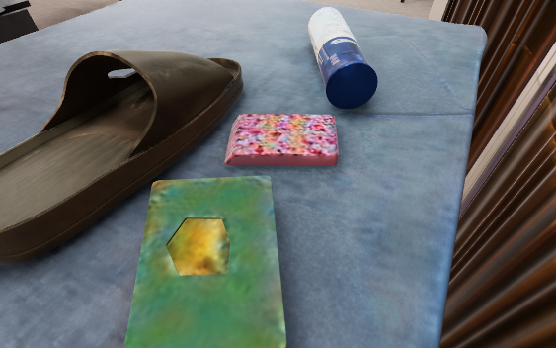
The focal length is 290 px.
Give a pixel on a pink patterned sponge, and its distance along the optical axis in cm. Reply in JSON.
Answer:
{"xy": [305, 135], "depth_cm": 27.2}

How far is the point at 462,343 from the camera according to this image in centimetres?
39.9

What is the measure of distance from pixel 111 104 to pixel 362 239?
0.897 feet

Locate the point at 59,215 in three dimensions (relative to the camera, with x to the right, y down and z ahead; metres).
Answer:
(-0.145, 0.027, 0.197)

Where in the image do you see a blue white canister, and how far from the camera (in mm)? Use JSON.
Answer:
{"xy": [338, 47], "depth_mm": 318}

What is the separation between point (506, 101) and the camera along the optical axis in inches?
22.58

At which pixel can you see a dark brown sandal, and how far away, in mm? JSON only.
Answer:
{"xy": [181, 109], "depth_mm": 252}

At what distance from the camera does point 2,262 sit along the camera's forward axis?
196 mm

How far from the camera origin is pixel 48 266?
20.0 cm

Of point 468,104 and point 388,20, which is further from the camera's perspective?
point 388,20

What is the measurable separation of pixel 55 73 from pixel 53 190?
0.844ft

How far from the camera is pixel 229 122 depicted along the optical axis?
1.019 feet

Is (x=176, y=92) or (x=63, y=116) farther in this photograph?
(x=63, y=116)

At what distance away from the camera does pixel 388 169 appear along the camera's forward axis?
0.858 ft

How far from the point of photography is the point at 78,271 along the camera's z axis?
19.8 centimetres

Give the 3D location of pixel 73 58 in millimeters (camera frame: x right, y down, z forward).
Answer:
(-288, -163, 414)

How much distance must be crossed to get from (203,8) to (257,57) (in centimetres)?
24.1

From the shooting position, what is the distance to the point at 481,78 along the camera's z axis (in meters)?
0.665

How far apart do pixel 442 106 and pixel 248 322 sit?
0.310m

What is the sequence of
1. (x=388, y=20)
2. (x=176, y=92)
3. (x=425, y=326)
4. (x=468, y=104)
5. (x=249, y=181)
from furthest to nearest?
(x=388, y=20)
(x=468, y=104)
(x=176, y=92)
(x=249, y=181)
(x=425, y=326)
